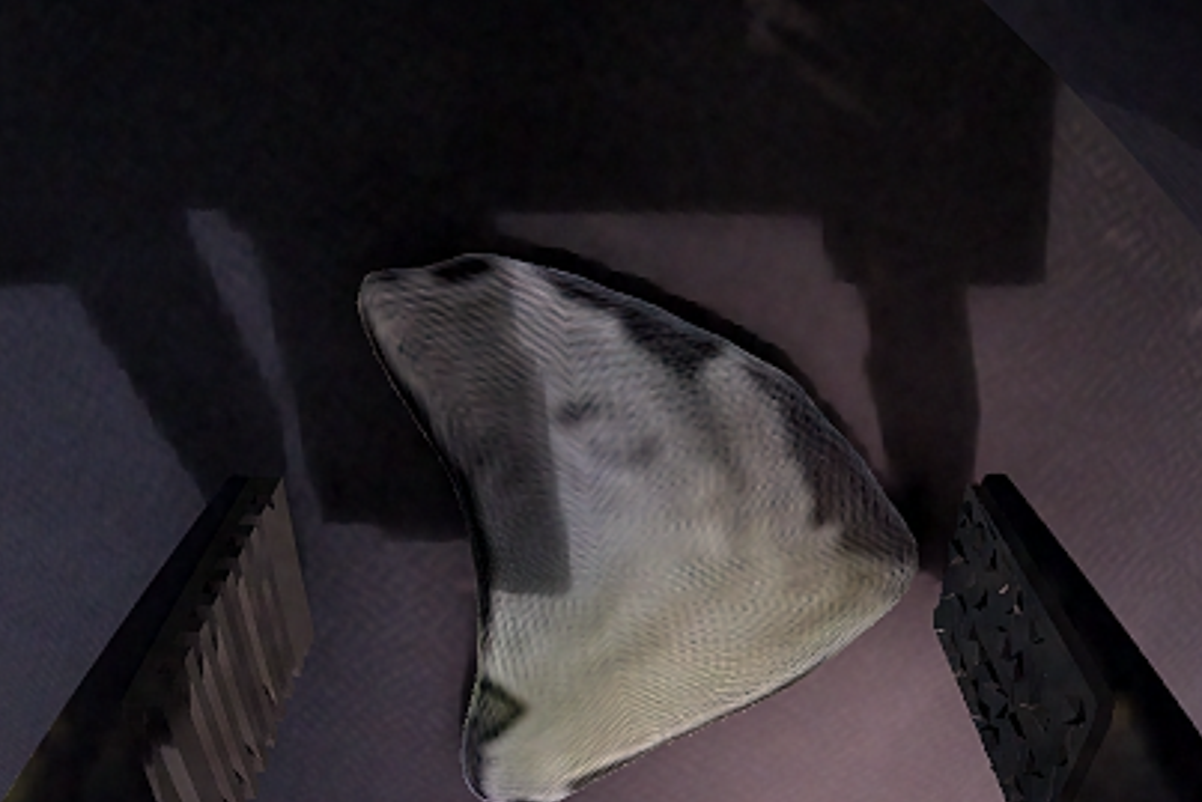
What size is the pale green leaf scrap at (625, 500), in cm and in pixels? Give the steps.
Physical size ≈ 4.6 cm
Endpoints: (468, 536), (852, 449)
Size in the image = √((852 − 468)² + (536 − 449)²) = 394 px
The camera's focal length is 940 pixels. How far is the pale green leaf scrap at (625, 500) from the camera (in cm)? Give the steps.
Depth = focal length × physical size ÷ size in the image = 940 × 4.6 ÷ 394 = 11.0 cm
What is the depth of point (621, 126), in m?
0.099
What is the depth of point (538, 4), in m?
0.095
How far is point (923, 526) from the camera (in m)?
0.115
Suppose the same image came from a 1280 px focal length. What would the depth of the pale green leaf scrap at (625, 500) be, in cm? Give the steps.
Depth = focal length × physical size ÷ size in the image = 1280 × 4.6 ÷ 394 = 14.9 cm
